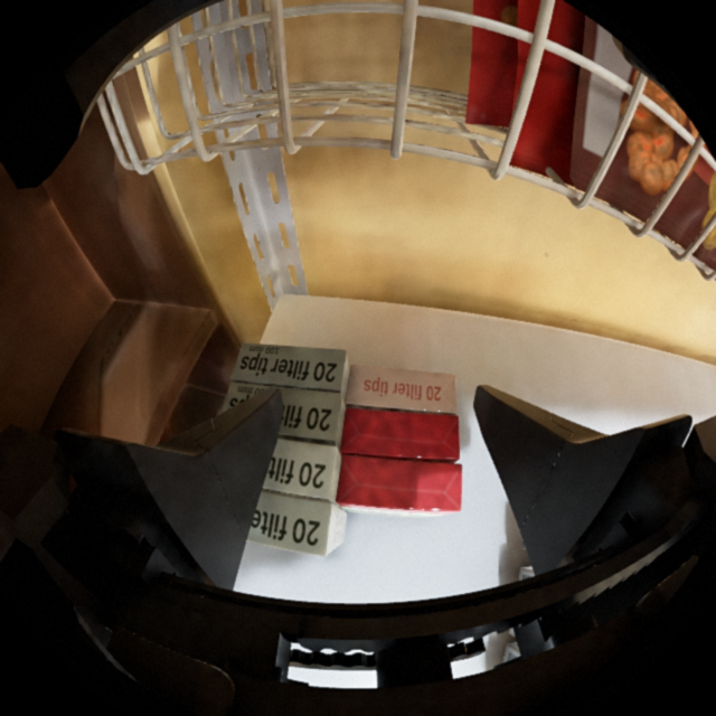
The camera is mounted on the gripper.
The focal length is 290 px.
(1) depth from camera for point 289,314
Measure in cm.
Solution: 28.7
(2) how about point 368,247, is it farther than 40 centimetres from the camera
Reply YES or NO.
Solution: NO
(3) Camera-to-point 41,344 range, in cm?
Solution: 25.1
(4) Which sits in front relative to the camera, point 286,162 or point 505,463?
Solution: point 505,463
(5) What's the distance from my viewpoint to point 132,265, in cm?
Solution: 30.4
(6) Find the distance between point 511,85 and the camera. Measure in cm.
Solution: 6.1
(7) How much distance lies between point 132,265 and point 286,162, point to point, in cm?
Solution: 27.2
